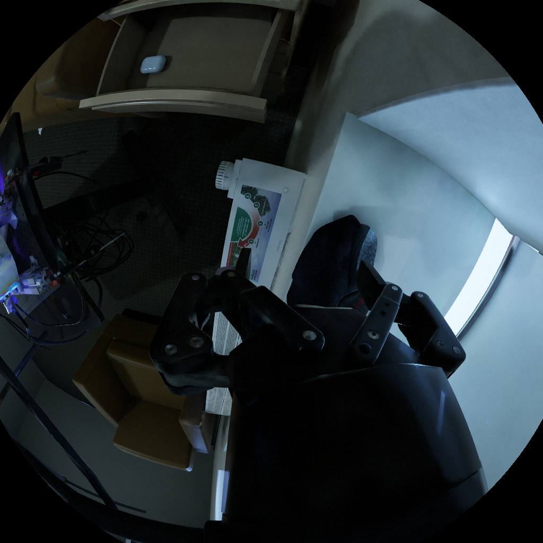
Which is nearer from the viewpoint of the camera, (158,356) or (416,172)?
(158,356)

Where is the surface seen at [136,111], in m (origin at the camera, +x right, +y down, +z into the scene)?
(-0.310, -0.368, 0.319)

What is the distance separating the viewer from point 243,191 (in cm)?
37.8

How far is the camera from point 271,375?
0.211 ft

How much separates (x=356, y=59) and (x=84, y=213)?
28.55 inches

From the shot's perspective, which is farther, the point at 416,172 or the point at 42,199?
the point at 42,199

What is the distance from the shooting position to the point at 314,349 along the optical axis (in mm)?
69

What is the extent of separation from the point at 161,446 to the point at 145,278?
1.106m

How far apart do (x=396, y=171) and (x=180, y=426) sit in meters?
1.637

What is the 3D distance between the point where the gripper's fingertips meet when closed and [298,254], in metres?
0.101

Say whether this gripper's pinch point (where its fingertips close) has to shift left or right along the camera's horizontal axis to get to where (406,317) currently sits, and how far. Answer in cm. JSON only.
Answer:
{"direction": "right", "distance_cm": 5.9}

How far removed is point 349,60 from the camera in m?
0.209

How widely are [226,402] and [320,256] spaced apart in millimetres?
821

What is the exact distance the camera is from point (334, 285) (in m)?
0.234

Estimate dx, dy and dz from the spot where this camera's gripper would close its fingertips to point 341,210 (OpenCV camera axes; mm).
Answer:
(56, -61, 67)

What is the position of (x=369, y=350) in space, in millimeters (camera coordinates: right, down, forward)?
(35, 28, 67)

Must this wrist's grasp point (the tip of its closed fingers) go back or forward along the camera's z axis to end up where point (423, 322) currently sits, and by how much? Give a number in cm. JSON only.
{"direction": "back", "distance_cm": 6.3}

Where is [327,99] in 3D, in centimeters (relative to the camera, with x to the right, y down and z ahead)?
(10.8, -33.2, 30.8)

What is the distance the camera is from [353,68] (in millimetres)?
193

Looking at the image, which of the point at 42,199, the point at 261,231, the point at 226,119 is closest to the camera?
the point at 261,231

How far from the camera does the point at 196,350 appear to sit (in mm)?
67

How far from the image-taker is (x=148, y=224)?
0.996m

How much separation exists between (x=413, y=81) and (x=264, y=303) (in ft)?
0.610

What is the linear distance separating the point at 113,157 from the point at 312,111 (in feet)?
3.370

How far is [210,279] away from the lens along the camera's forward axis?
11.6cm

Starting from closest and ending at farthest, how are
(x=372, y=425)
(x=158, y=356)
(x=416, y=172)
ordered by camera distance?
(x=372, y=425) < (x=158, y=356) < (x=416, y=172)

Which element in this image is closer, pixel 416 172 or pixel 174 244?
pixel 416 172
